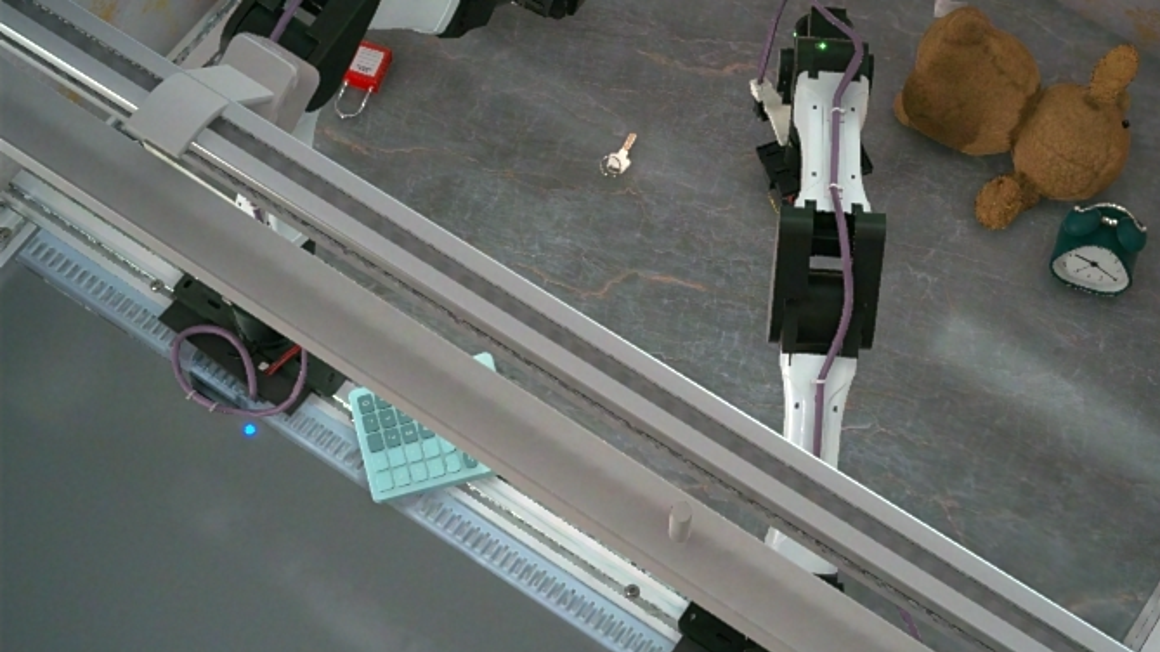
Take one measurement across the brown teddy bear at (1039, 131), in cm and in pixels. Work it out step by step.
Real size ≈ 23.8 cm
Endpoints: (897, 95), (1128, 155)
Size in pixels = √((1128 − 897)² + (155 − 95)²) = 239 px
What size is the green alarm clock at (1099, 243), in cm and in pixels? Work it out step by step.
Real size ≈ 9.4 cm
Endpoints: (1084, 290), (1113, 205)
Size in pixels = √((1113 − 1084)² + (290 − 205)²) = 90 px
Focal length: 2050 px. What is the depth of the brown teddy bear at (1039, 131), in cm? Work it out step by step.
Distance = focal length × real size ÷ size in pixels = 2050 × 23.8 ÷ 239 = 204.1 cm
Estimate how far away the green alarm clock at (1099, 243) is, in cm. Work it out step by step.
Distance = focal length × real size ÷ size in pixels = 2050 × 9.4 ÷ 90 = 214.1 cm
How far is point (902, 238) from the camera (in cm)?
209.4
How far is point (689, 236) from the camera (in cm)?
208.8
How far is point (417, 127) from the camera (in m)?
2.130
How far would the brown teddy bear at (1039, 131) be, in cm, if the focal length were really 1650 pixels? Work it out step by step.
Distance = focal length × real size ÷ size in pixels = 1650 × 23.8 ÷ 239 = 164.3 cm
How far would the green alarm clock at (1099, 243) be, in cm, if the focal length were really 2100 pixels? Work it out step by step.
Distance = focal length × real size ÷ size in pixels = 2100 × 9.4 ÷ 90 = 219.3 cm
